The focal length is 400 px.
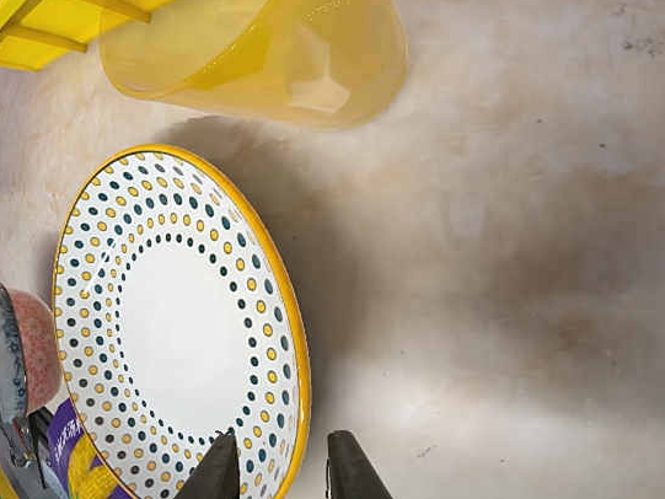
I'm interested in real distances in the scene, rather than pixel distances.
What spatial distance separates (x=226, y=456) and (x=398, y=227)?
10.1cm

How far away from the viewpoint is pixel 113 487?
221 millimetres

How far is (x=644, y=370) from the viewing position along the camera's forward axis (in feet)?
0.35

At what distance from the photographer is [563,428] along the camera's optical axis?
0.392 feet

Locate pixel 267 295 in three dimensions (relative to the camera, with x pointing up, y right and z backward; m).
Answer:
(-0.020, -0.027, -0.165)

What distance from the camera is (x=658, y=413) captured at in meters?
0.10

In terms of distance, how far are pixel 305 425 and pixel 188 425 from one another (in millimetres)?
104

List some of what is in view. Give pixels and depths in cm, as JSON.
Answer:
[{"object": "blue-grey bowl", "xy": [4, 370], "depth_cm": 19.7}, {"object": "yellow-rimmed plate", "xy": [208, 280], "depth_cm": 18.4}]

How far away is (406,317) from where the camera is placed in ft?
0.49

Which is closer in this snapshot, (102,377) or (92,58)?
(102,377)

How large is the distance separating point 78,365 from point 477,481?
0.25 metres

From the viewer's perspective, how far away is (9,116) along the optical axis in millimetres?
377

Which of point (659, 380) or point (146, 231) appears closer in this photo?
point (659, 380)

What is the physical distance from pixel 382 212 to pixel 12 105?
51.4 centimetres

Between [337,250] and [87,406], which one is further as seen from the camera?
[87,406]

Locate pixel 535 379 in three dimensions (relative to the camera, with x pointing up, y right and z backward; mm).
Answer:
(-47, 73, -125)

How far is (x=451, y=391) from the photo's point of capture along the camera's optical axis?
0.459ft

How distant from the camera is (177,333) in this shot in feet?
0.65
